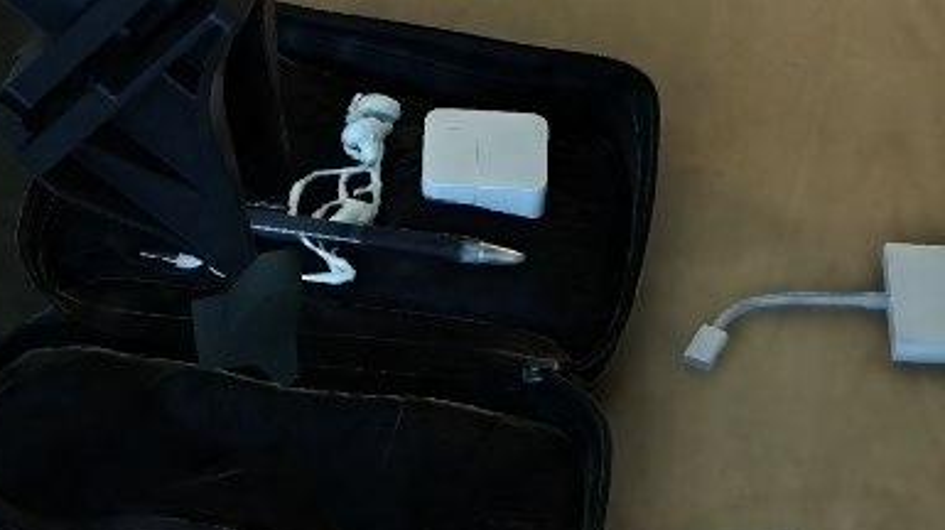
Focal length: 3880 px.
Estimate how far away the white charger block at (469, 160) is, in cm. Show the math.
Real size ≈ 4.4 cm
Edge pixels: (422, 157), (546, 166)
Apparent size = √((546 − 422)² + (166 − 157)²) = 124 px
Distance = focal length × real size ÷ apparent size = 3880 × 4.4 ÷ 124 = 137.7 cm
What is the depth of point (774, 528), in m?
1.302
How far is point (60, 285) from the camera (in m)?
1.376
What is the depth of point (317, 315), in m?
1.358
